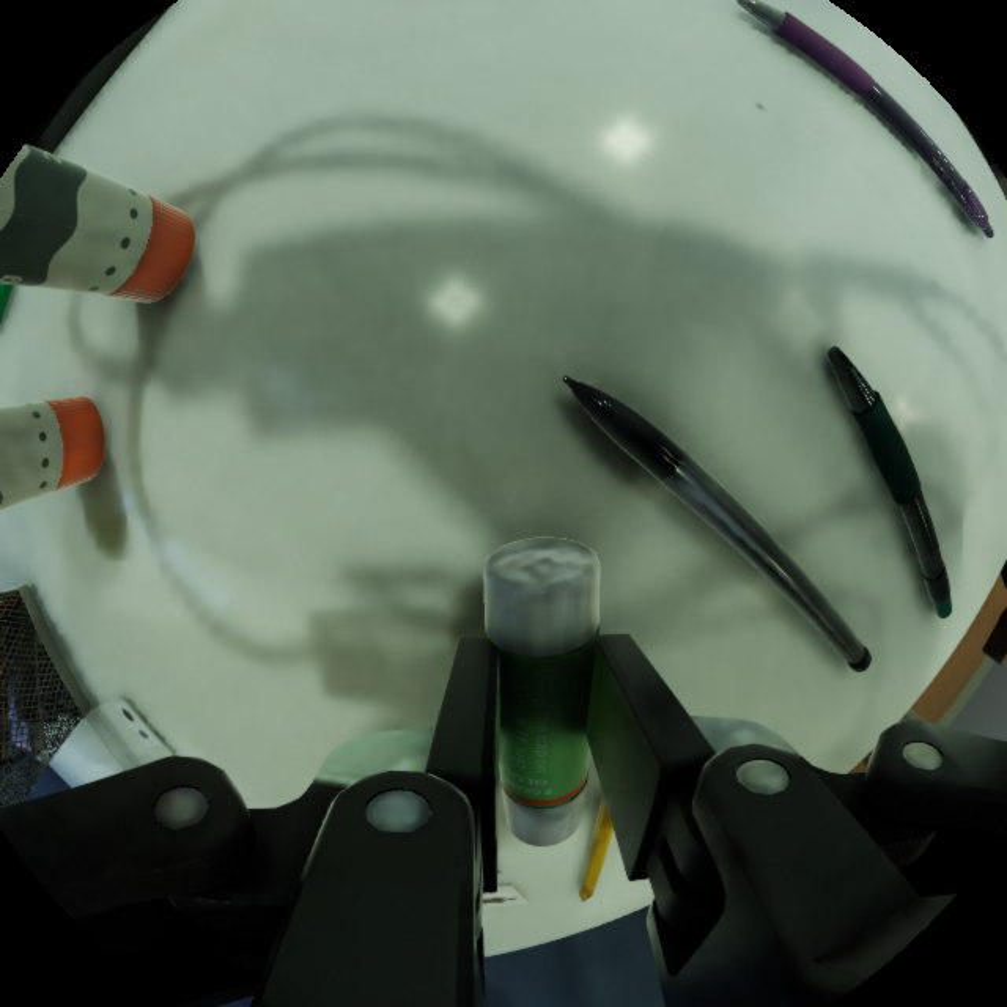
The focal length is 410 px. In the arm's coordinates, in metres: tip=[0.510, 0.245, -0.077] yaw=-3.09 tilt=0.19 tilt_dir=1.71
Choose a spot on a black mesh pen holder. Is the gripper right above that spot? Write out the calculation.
Black mesh pen holder: at (82, 707)
Where the gripper would land: (537, 651)
Offset right in the picture ≈ -0.203 m
Offset up in the picture ≈ -0.068 m
Picture right, in the arm's axes = (cos(yaw), sin(yaw)) = (cos(-3.09), sin(-3.09)) = (-0.999, -0.052)
Picture up, in the arm's axes = (-sin(yaw), cos(yaw)) = (0.052, -0.999)
Move = offset right * picture right + offset up * picture up = -0.203 * (-0.999, -0.052) + (-0.068) * (0.052, -0.999) = (0.199, 0.078) m
Goal = tip + move = (0.510, 0.245) + (0.199, 0.078) = (0.709, 0.323) m
Distance to move = sqrt(0.199^2 + 0.078^2) = 0.214 m
Lined up (within 0.02 m)? 0.214 >= 0.02, so no
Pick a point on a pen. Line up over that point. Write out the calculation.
Pen: at (900, 472)
Where the gripper would land: (537, 651)
Offset right in the picture ≈ 0.105 m
Offset up in the picture ≈ 0.040 m
Picture right, in the arm's axes = (cos(yaw), sin(yaw)) = (cos(-3.09), sin(-3.09)) = (-0.999, -0.052)
Picture up, in the arm's axes = (-sin(yaw), cos(yaw)) = (0.052, -0.999)
Move = offset right * picture right + offset up * picture up = 0.105 * (-0.999, -0.052) + 0.040 * (0.052, -0.999) = (-0.103, -0.045) m
Goal = tip + move = (0.510, 0.245) + (-0.103, -0.045) = (0.407, 0.200) m
Distance to move = sqrt((-0.103)^2 + (-0.045)^2) = 0.112 m
Lined up to begin with (within 0.02 m)? 0.112 >= 0.02, so no
